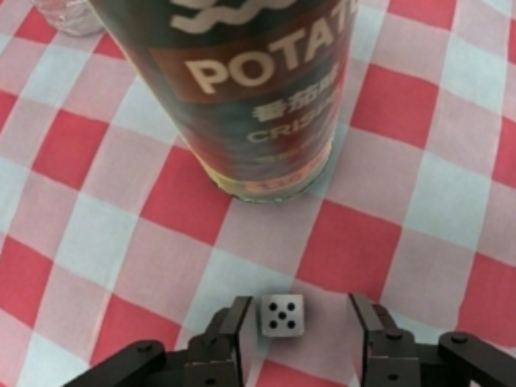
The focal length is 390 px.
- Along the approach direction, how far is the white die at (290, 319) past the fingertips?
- Roughly 0.4 in
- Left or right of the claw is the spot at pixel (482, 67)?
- Right
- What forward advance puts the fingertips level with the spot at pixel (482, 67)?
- Roughly 2.9 in
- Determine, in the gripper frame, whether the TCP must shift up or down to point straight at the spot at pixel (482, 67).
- Up
